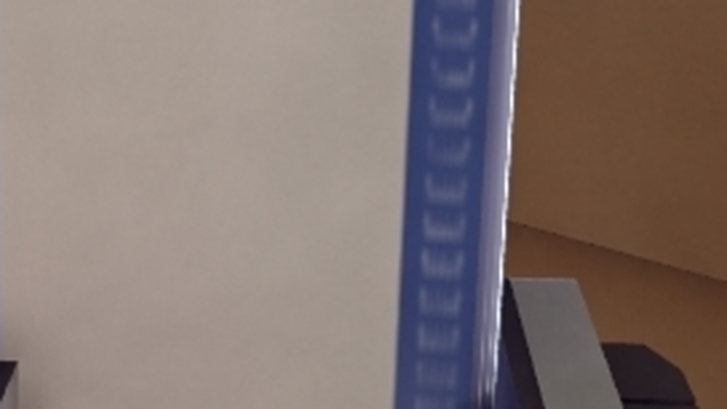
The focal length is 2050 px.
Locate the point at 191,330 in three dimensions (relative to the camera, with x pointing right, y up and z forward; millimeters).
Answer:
(-11, -8, 133)

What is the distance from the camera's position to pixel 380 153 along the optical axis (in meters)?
0.13

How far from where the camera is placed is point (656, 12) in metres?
0.80

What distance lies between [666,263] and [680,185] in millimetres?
33

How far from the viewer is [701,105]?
79.7 cm

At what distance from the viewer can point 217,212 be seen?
5.13 inches

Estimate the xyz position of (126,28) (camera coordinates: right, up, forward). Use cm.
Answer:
(-1.5, 1.1, 12.6)

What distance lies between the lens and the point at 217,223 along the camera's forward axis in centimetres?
13.0

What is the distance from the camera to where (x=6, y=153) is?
12.9 centimetres

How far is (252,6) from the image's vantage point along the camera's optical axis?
12.6 cm

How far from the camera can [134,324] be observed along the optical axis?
13.3 centimetres

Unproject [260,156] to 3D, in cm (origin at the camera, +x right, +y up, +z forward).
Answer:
(-0.6, 0.3, 12.9)

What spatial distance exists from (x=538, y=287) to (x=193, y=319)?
1.19 inches

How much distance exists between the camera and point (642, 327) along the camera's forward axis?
760 millimetres
